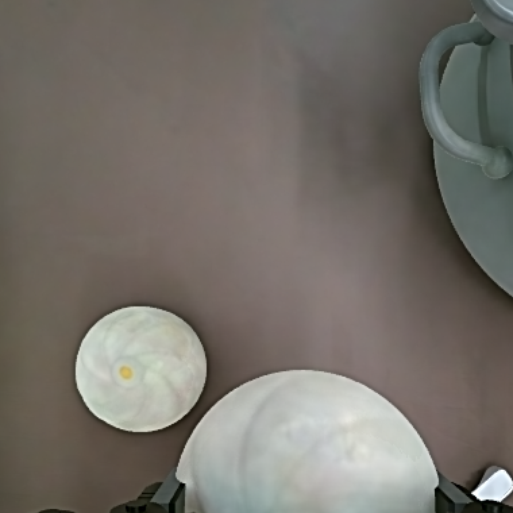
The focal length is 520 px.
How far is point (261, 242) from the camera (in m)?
0.35
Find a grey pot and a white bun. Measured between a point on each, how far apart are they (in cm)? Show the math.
Grey pot: pixel (478, 96), depth ≈ 25.0 cm
White bun: pixel (124, 378), depth ≈ 30.4 cm
Difference across the image ≈ 23.4 cm
Depth difference = 30.4 - 25.0 = 5.4 cm
Straight-line distance = sqrt(difference across the image^2 + depth difference^2) = sqrt(23.4^2 + 5.4^2) = 24.0 cm
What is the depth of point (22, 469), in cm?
35.3
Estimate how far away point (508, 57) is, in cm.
21.9
